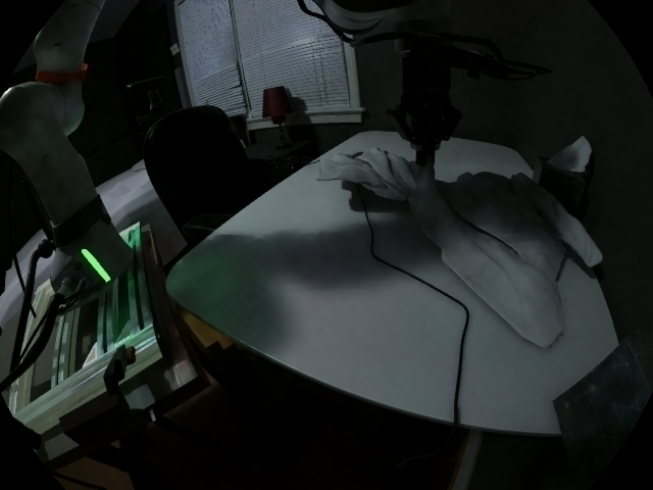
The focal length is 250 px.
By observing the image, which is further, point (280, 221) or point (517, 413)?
point (280, 221)

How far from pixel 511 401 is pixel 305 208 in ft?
1.671

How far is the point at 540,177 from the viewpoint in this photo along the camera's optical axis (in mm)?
358

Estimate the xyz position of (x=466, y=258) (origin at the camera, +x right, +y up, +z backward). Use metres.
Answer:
(0.208, -0.020, -0.326)

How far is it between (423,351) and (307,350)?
133 mm

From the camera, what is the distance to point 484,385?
194mm

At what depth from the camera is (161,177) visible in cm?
73.4

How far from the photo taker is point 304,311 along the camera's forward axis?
314mm

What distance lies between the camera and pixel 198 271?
40.9 cm

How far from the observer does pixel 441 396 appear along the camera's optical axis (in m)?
0.197

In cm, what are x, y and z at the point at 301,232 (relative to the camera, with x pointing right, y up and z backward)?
(-4.8, 2.4, -46.9)

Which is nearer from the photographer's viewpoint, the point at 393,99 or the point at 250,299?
the point at 250,299

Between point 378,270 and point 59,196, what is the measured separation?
0.534 metres

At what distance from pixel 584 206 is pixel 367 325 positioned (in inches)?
22.09

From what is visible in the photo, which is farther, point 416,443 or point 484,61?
point 416,443

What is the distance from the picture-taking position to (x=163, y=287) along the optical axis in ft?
1.251

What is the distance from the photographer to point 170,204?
2.586 feet
